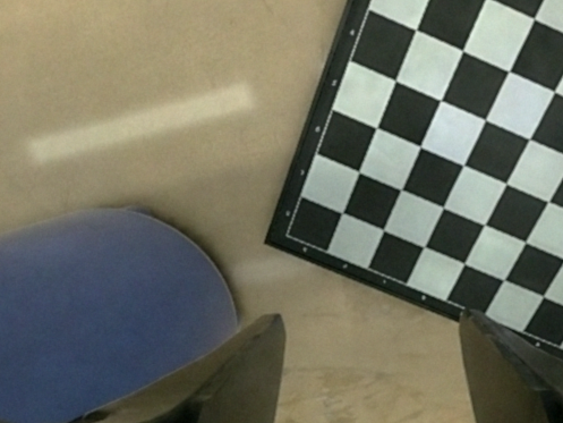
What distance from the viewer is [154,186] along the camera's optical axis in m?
0.444

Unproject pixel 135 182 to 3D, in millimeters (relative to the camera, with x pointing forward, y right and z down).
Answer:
(448, -114, -21)

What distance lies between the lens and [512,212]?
34.6 cm

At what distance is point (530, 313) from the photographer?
0.361 metres

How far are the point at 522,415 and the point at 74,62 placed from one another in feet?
1.413

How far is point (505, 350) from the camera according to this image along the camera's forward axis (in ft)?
0.317

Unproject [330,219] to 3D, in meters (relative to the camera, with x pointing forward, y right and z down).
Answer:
(0.387, 0.045, 0.008)

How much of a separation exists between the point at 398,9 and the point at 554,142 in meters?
0.145

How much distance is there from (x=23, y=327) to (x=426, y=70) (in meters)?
0.286

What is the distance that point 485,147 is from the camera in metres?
0.340

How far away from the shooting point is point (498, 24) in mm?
318

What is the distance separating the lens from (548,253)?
0.346 metres

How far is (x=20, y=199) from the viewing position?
482 mm

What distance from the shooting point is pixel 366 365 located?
0.439 meters

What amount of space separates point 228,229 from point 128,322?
0.153m

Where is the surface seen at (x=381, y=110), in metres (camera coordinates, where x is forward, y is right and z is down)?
(0.354, 0.079, -0.072)
